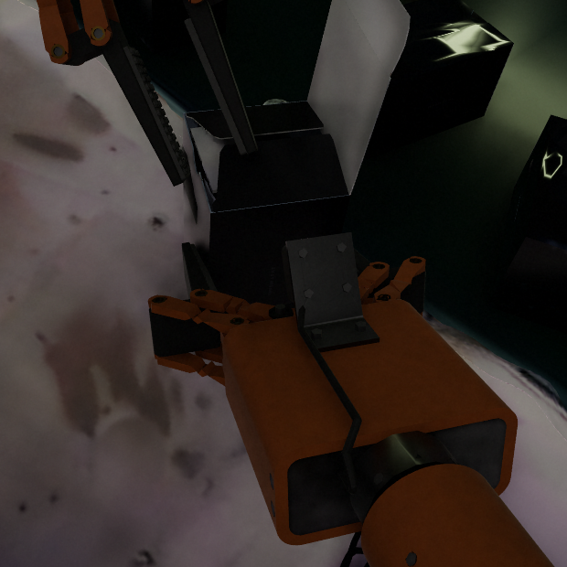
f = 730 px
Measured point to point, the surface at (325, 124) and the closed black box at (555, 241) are 148 mm apart.
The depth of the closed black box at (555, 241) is 409 mm.
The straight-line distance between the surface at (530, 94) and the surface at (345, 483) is 467 mm.
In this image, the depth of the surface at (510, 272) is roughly 434 mm.
